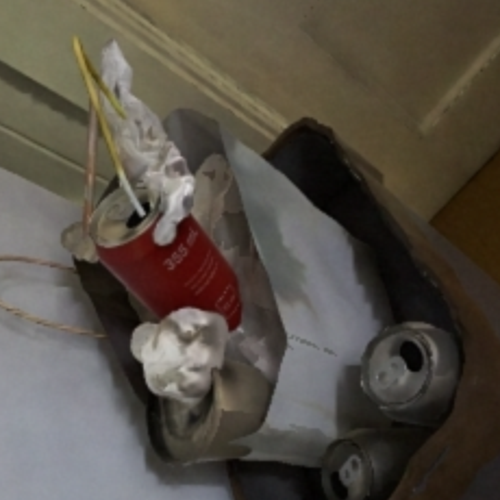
width check, the used tissue ball @ 166,359 vs 140 mm: is it wider
(Y/N) N
Quick one: depth of the drink can @ 431,375? Use millimetres. Tell me briefly. Roughly 395 mm.
